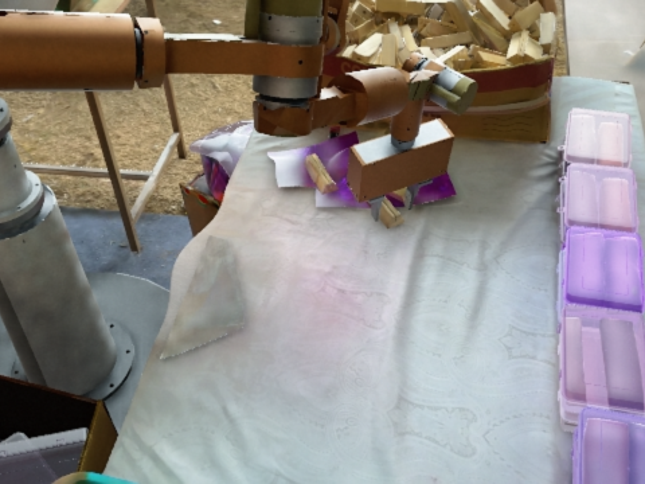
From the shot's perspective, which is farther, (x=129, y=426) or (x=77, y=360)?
(x=77, y=360)

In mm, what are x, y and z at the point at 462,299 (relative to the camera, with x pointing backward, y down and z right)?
(-1118, 85, 208)

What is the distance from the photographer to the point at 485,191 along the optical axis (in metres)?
1.298

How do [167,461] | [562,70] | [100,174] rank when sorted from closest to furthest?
[167,461] → [100,174] → [562,70]

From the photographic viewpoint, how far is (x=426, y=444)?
94.0 cm

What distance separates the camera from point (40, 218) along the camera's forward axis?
1.242m

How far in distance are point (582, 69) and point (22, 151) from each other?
2098 millimetres

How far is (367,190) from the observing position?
3.734ft

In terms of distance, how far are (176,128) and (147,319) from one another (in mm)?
1101

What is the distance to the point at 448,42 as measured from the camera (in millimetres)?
1408

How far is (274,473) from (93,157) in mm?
2003

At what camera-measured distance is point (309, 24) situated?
69.0 centimetres

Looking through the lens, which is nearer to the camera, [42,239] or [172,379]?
[172,379]

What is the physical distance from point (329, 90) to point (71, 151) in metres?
2.112

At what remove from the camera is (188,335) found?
3.579ft

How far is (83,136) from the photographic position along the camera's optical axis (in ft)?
9.140

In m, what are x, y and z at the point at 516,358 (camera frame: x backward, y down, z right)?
(-1.032, 0.159, 0.265)
